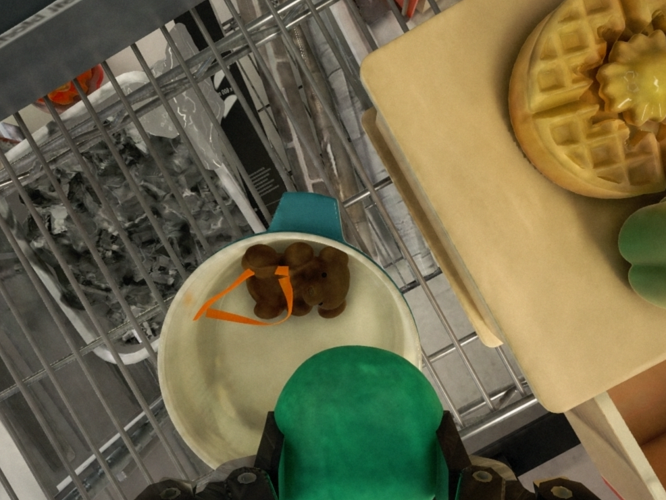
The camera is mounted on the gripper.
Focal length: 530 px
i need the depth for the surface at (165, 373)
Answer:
25.5 cm.
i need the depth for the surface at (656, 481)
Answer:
20.7 cm.
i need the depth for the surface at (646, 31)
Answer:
17.0 cm.
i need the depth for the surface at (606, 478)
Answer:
28.2 cm.
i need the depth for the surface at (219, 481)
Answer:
14.9 cm.
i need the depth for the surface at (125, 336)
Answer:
83.0 cm.
